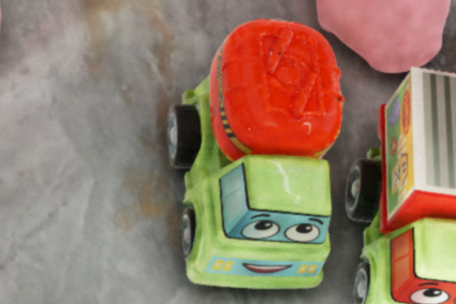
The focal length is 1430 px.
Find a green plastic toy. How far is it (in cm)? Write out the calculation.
Location: (294, 92)
Endpoints: (238, 287), (264, 19)
Apparent span = √((264 - 238)² + (287 - 19)²) = 269 px
True span ≈ 5.5 cm
Depth = focal length × true span / apparent span = 1430 × 5.5 / 269 = 29.2 cm
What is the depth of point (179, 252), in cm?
30.2
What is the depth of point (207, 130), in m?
0.298
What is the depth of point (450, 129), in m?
0.290
